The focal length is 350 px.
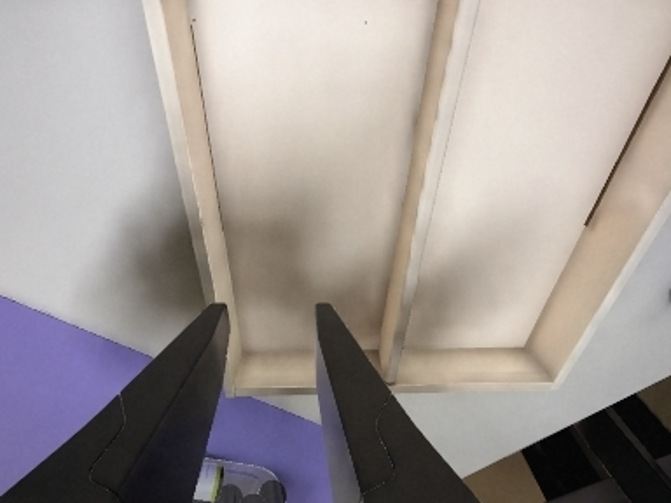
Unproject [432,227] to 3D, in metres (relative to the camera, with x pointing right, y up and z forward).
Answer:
(0.044, 0.011, 0.169)

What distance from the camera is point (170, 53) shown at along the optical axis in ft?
0.318

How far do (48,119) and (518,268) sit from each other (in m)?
0.219

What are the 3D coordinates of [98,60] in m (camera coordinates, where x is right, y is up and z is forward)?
(-0.085, 0.068, 0.118)

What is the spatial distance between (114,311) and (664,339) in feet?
1.048

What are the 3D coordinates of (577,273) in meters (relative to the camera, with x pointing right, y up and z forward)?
(0.115, -0.011, 0.181)

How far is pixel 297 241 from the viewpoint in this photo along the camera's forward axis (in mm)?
166

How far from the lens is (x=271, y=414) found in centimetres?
24.2

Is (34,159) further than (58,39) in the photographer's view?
Yes

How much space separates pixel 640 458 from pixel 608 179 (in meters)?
0.233

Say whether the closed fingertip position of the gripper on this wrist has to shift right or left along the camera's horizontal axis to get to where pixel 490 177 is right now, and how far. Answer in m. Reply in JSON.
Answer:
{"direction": "right", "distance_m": 0.083}

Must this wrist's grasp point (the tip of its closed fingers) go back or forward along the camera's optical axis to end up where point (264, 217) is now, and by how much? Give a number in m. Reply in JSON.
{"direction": "forward", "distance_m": 0.060}

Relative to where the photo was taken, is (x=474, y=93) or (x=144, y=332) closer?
(x=474, y=93)

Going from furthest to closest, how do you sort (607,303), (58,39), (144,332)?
(144,332) → (607,303) → (58,39)

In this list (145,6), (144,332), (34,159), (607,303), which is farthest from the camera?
(144,332)

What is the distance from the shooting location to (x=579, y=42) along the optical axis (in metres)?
0.132

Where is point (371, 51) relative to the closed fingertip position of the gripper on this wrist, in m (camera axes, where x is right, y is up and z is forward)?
(0.030, 0.088, 0.028)

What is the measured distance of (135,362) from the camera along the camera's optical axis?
203 millimetres

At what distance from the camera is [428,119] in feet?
0.409

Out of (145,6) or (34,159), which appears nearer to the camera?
(145,6)

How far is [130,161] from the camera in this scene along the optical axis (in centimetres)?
13.9

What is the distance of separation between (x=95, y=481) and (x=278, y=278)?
13.2 cm

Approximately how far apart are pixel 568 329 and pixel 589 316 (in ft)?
0.049

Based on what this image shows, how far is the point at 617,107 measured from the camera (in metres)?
0.146

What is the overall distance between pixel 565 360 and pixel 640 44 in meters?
0.140

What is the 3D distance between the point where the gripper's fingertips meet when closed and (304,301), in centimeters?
9.0

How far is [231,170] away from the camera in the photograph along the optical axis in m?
0.144
